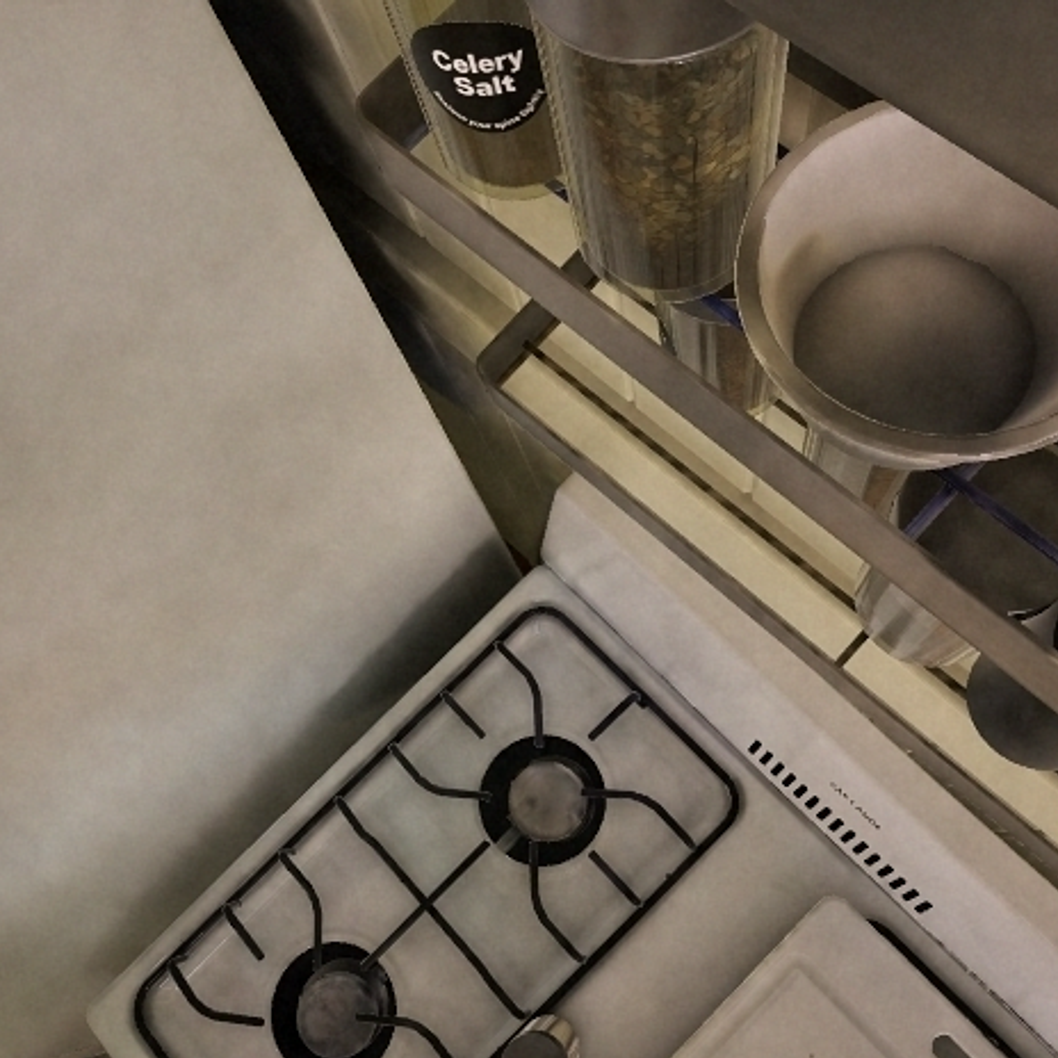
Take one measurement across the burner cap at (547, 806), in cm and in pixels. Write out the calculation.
Actual size: about 6.1 cm
Edge pixels: (547, 761), (547, 841)
Size in the image = 841 - 761 = 80 px
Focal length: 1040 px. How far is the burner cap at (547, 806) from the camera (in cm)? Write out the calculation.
Distance = focal length * actual size / size in the image = 1040 * 6.1 / 80 = 79.3 cm
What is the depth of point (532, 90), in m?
0.207
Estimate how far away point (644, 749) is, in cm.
82.9
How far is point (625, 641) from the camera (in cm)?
83.0
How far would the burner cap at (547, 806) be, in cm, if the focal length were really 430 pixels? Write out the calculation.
Distance = focal length * actual size / size in the image = 430 * 6.1 / 80 = 32.8 cm
